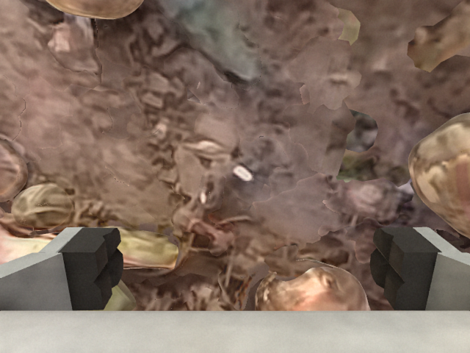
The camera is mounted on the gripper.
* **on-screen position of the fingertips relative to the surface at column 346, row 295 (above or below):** above
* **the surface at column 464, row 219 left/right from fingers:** 7.7 centimeters right
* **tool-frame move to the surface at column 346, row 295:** 4.9 centimeters right / 4.8 centimeters down / 3.8 centimeters forward
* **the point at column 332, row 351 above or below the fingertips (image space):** below
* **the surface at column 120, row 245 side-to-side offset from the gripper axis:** 6.4 centimeters left
